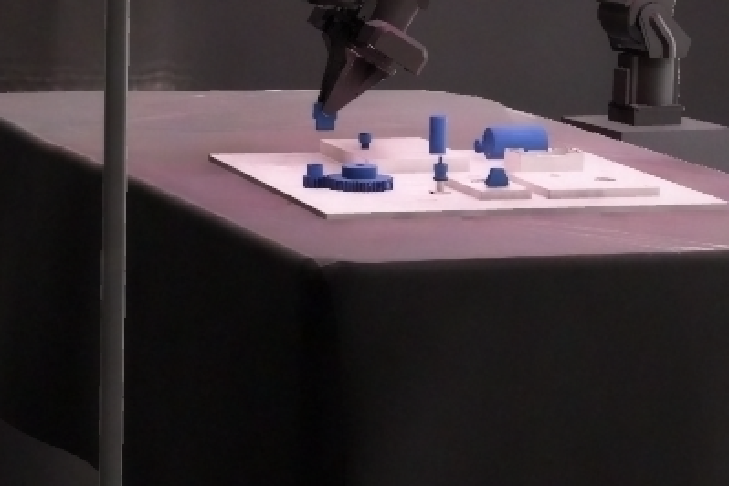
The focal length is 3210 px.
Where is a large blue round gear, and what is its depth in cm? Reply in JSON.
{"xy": [353, 181], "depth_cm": 291.5}
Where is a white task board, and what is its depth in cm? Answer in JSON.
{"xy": [413, 163], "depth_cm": 305.5}
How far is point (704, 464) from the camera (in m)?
2.679
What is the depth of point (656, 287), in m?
2.654
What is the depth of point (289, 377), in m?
2.588
